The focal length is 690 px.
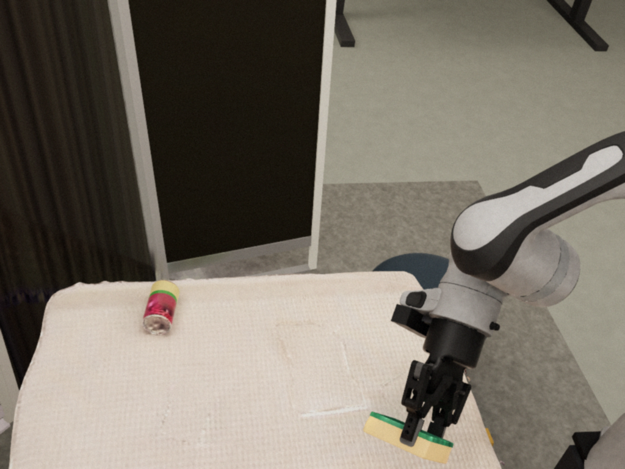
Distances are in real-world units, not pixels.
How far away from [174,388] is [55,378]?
19.4cm

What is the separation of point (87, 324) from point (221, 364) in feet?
0.833

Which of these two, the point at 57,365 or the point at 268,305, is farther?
the point at 268,305

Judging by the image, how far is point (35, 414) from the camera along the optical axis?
108.5 cm

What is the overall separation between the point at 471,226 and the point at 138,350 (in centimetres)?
65.9

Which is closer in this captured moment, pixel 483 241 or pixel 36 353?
pixel 483 241

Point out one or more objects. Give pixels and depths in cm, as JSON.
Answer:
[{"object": "red can", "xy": [160, 299], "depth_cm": 121.4}]

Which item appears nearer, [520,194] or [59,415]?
[520,194]

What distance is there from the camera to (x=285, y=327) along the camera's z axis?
4.166ft

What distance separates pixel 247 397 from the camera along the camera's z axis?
1.149 m

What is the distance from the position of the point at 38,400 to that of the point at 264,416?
362mm

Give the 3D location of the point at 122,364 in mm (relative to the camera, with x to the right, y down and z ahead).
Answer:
(-322, 221, 1171)

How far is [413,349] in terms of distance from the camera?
1.262 meters

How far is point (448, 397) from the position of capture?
0.923 m

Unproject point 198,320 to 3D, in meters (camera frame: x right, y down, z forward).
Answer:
(-0.209, 0.158, 1.258)

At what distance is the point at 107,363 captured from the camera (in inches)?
46.03

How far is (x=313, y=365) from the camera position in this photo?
1212 mm

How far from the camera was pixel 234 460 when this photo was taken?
41.86 inches
